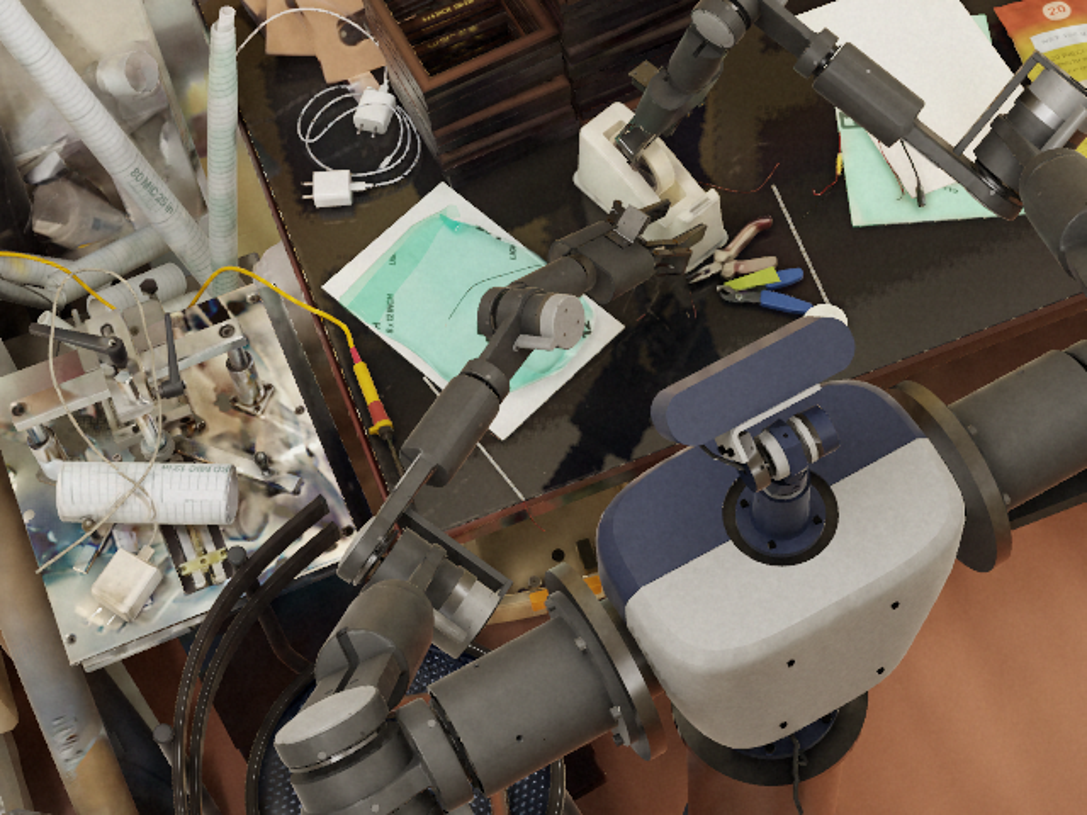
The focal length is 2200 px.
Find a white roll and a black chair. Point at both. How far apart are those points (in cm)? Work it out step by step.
White roll: at (163, 484), depth ≈ 247.0 cm
Black chair: at (270, 773), depth ≈ 253.6 cm
Offset across the image ≈ 35.4 cm
Depth offset = 253.6 − 247.0 = 6.6 cm
Distance = √(offset across the image² + depth offset²) = √(35.4² + 6.6²) = 36.0 cm
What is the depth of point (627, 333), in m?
2.58
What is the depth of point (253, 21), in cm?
284.5
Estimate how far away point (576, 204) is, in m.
2.67
